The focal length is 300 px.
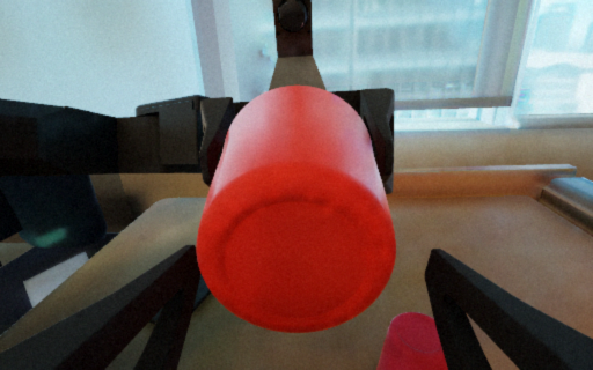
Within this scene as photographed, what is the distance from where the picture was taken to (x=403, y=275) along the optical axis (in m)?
0.464

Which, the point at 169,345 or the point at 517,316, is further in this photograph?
the point at 169,345

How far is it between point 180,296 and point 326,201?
0.204 ft

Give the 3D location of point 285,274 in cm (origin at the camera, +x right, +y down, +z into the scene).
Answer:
(-0.3, 2.4, 7.9)

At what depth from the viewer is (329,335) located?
1.213 ft

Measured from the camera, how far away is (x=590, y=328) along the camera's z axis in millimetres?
360

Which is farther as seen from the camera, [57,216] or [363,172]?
[57,216]

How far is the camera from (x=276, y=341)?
36.6 cm

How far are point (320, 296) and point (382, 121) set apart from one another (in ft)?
0.296

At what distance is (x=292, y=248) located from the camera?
7.6cm

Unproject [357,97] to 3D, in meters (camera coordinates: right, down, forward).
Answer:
(0.039, -0.056, 0.191)

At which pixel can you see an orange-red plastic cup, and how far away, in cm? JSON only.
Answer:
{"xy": [330, 232], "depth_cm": 7.4}

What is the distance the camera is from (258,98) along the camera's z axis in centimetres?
13.5

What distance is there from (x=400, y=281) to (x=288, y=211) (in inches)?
17.17

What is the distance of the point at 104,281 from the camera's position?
48.9 cm

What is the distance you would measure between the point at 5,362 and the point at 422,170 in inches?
28.95

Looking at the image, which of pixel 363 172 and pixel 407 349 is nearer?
pixel 363 172

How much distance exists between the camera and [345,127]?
0.105m
